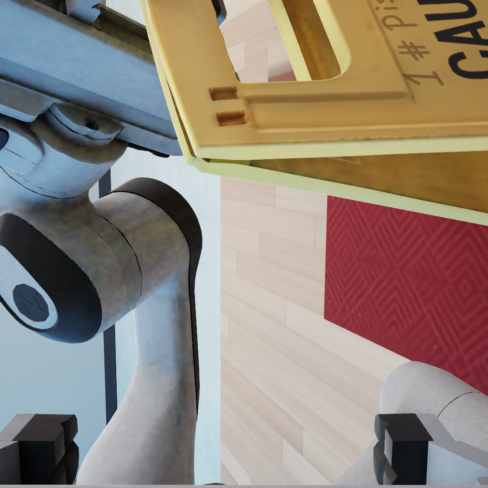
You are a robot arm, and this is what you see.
[request] Still short of pixel (39, 236) after the jaws advance 6 in straight ahead? Reply YES or NO.
[reply] YES
[request] Lining up with pixel (39, 236) — what's the left/right and up/down move for the gripper?
[reply] 5.5 in left / 0.8 in up
[request] My fingers need to get to pixel (3, 153). Left or right, up or down, forward or back, by how much each?
[reply] 5.9 in left / 3.0 in up / 8.8 in forward
[request] In your own frame, how far and which ways do you need to move to touch pixel (397, 141)?
[reply] 3.2 in right / 3.2 in up / 5.7 in forward
